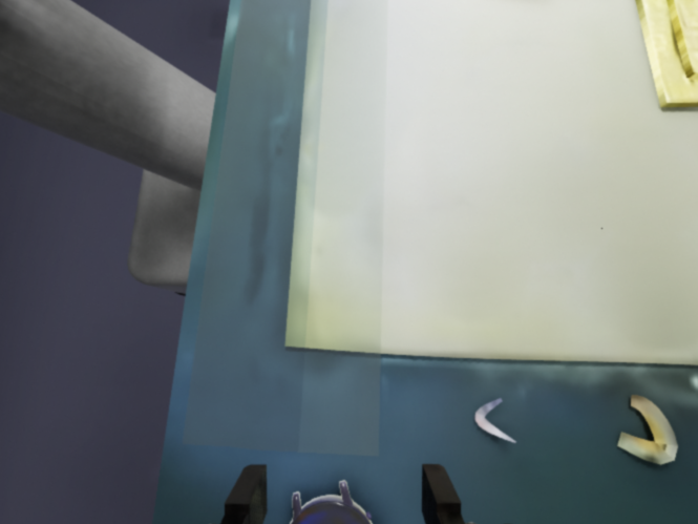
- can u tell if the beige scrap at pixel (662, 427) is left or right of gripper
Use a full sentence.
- To line up with the beige scrap at pixel (662, 427), the gripper must shift right.
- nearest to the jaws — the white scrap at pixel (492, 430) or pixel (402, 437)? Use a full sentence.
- Of the white scrap at pixel (492, 430) and pixel (402, 437), the one closer to the gripper's fingertips is pixel (402, 437).
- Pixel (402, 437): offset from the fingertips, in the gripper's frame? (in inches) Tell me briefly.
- You'd move 1.3 inches right, 0.6 inches down and 2.3 inches forward.
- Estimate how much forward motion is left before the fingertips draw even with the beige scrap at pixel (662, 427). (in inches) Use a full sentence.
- For the fingertips to be even with the beige scrap at pixel (662, 427), the arm must advance 2.2 inches.
